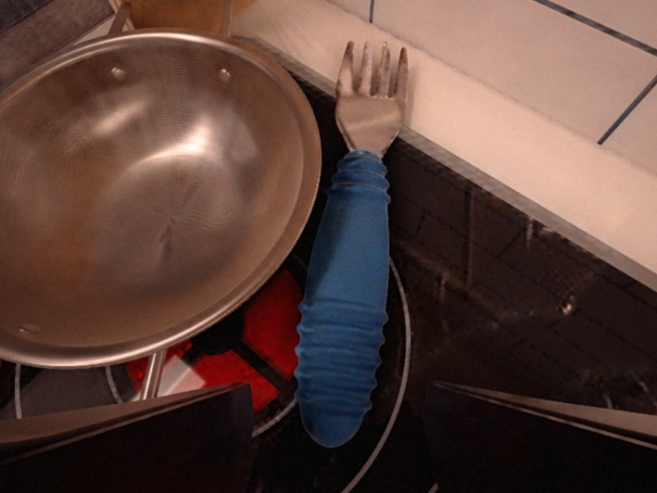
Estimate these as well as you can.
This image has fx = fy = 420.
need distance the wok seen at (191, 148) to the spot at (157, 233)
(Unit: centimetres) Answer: 3.2cm or so.
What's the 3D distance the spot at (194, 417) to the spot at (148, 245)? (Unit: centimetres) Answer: About 8.5cm apart.
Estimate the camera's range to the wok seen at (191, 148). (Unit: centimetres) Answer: Estimated at 14.2cm.
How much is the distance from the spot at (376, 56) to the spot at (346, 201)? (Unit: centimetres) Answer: They're about 8.1cm apart.
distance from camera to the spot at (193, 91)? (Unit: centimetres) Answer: The camera is 13.8cm from the spot at (193, 91).
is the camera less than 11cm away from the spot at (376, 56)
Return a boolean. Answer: False
